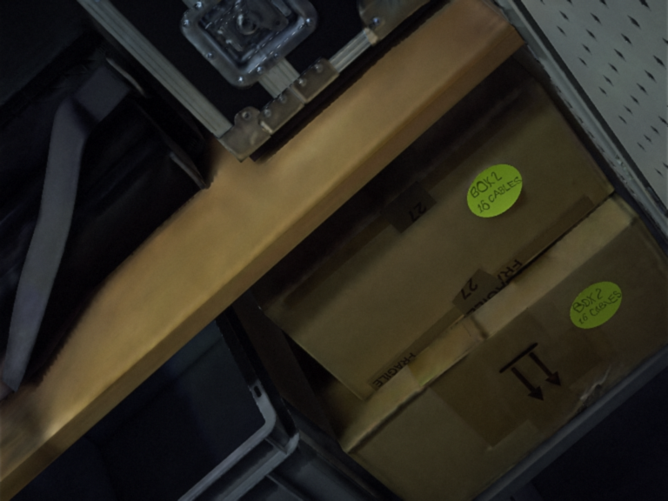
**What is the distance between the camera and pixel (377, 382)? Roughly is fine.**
5ft

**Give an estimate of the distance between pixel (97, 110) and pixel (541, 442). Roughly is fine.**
2ft

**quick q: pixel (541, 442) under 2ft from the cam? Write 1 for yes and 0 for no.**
0

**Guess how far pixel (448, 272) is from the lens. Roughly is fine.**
5ft

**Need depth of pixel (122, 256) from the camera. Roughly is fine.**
4ft

